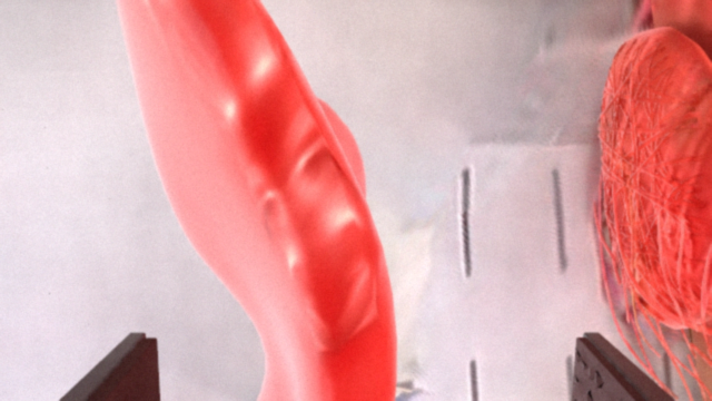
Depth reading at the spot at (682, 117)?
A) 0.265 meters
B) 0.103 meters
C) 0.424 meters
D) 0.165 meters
C)
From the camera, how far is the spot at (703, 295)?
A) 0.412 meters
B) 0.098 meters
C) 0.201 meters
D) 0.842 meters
A)
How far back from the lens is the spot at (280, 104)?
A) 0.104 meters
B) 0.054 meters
A)
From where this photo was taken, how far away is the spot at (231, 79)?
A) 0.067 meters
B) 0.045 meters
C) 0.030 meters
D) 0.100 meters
D)
